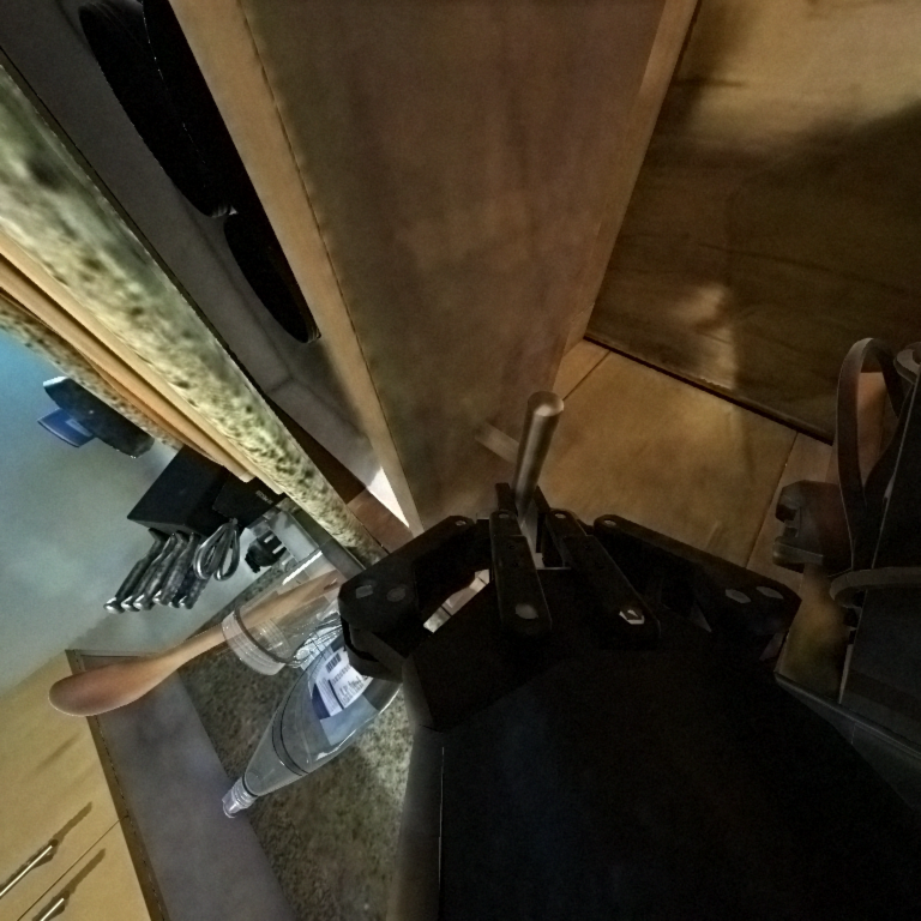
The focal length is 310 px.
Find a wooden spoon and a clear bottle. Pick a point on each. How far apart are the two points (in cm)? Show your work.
Wooden spoon: pixel (130, 675), depth ≈ 34.8 cm
Clear bottle: pixel (299, 747), depth ≈ 36.8 cm
Gap across the image ≈ 20.6 cm
Depth gap = 36.8 - 34.8 = 2.0 cm
Straight-line distance = sqrt(gap across the image^2 + depth gap^2) = sqrt(20.6^2 + 2.0^2) = 20.7 cm
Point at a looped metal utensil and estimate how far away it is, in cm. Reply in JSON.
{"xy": [217, 569], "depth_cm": 55.3}
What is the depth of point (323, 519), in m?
0.359
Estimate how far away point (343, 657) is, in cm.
41.9
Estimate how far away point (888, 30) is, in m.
0.380
